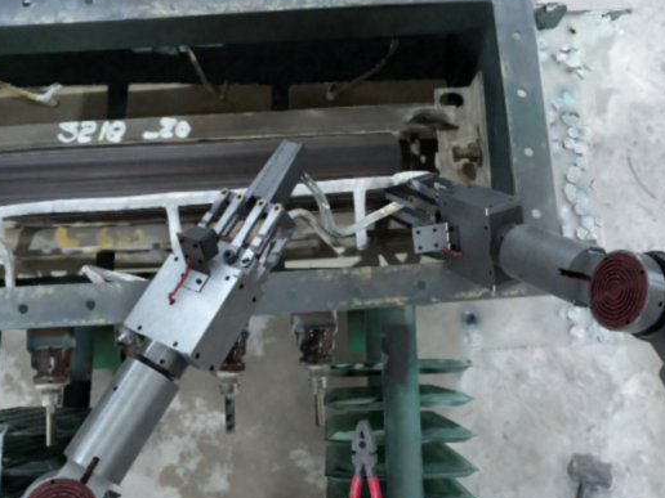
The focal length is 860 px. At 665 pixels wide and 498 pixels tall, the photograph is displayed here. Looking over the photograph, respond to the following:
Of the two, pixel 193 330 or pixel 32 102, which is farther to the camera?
pixel 32 102

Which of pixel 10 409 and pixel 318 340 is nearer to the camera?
pixel 318 340

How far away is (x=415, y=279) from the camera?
0.886 m

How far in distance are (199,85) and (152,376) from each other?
571 mm

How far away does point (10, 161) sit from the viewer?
3.454ft

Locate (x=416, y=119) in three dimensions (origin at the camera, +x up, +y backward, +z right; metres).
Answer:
(0.162, -1.064, 0.105)

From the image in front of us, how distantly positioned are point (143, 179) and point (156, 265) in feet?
0.440

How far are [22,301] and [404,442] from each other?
0.490 m

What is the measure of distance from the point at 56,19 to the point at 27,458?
580 millimetres

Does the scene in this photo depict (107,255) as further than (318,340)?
Yes

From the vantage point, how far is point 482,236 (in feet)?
2.566

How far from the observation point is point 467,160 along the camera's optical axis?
1081mm

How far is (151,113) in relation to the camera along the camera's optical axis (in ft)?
3.778

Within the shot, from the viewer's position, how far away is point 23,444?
4.365 feet

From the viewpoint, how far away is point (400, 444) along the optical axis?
108.7 centimetres

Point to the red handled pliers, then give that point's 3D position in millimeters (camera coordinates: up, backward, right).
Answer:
[366,453], at (-257, -1088, 43)

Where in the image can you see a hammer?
(583,474)

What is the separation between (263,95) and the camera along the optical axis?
1.157 meters

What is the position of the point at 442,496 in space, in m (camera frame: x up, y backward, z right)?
(-0.329, -1.154, 0.147)
